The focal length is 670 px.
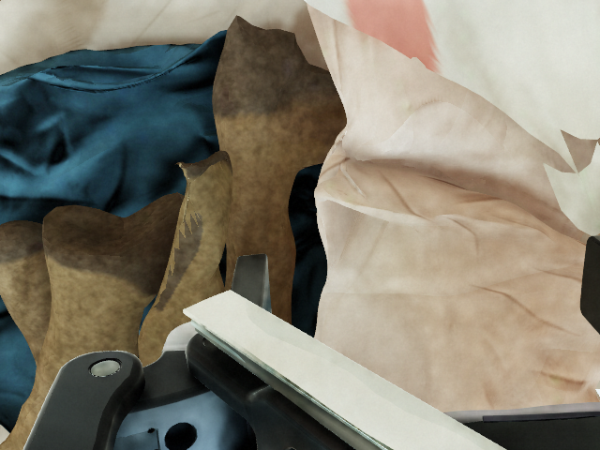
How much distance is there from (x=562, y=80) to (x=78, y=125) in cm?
14.7

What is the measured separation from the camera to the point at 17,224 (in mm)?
229

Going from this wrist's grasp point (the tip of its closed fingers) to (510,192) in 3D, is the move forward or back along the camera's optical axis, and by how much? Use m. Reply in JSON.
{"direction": "forward", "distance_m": 0.036}

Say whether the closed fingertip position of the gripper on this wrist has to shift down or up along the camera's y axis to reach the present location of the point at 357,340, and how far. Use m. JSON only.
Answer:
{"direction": "down", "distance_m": 0.026}

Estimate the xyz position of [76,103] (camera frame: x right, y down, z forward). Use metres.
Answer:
(-0.071, -0.039, 0.214)

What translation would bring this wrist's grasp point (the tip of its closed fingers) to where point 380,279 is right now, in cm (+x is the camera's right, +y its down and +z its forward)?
(-0.7, 0.6, 2.4)

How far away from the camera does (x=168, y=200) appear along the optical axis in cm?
20.6

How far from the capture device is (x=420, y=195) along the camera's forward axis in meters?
0.187

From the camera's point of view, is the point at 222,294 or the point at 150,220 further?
the point at 150,220

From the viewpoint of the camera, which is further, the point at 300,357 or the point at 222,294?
the point at 222,294

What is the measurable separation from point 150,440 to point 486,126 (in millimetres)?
124

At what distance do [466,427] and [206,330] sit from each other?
46 millimetres

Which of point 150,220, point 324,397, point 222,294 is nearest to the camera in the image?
point 324,397

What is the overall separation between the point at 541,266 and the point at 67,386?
15.2 cm

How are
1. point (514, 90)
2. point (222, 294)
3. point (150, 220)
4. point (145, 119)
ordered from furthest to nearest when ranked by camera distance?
point (145, 119) > point (150, 220) > point (514, 90) > point (222, 294)

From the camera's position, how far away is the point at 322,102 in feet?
0.721

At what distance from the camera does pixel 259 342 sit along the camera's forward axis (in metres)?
0.102

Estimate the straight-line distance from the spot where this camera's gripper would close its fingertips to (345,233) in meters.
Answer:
0.029

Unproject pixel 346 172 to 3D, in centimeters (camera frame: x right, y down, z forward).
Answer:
(1.3, -1.5, 18.8)

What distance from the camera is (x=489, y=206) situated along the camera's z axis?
0.195m

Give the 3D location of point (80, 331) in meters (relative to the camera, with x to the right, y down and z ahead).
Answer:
(-0.064, 0.031, 0.196)

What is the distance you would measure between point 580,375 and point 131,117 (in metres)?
0.172

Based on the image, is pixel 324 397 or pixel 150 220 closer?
pixel 324 397

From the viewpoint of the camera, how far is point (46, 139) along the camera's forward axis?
0.218 m

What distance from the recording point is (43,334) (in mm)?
232

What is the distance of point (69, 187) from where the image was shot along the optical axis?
0.229m

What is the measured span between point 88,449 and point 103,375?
0.019 meters
